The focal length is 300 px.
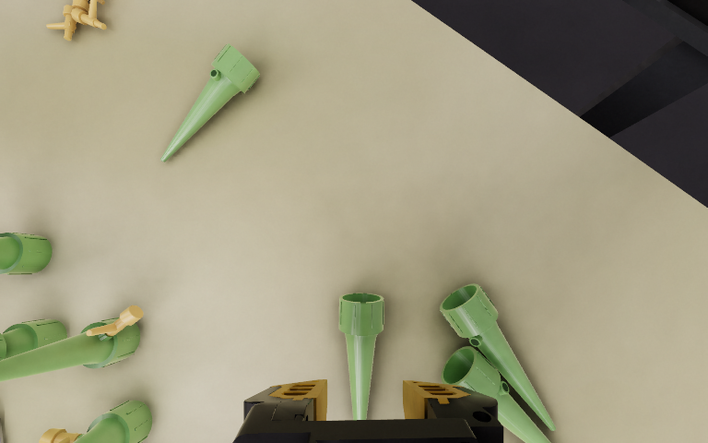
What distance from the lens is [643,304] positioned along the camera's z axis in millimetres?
206

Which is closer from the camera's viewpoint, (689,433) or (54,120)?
(689,433)

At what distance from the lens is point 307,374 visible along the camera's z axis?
21.1cm

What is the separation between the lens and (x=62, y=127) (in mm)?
253

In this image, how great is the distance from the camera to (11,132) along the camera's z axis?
0.26m

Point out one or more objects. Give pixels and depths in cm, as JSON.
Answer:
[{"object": "loose green spike", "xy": [476, 321], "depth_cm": 18.3}, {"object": "tan valve", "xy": [71, 25], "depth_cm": 26.1}]

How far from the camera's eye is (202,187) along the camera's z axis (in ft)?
0.78

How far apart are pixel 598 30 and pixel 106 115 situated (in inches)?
56.26

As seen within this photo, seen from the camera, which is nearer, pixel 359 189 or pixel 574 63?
pixel 359 189

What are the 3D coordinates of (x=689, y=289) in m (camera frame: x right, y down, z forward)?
(0.229, 0.046, 0.206)

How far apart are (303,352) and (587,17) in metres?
1.43

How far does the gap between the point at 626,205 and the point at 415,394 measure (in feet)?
0.69

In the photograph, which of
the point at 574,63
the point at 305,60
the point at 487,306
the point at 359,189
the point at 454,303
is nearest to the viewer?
the point at 487,306

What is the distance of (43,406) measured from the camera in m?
0.22

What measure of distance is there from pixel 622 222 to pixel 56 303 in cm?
42.3

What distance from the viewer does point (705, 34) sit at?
22.3 cm

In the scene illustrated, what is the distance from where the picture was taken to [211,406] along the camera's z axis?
0.21 metres

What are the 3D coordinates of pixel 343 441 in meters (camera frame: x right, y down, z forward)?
(-0.003, 0.062, 0.084)
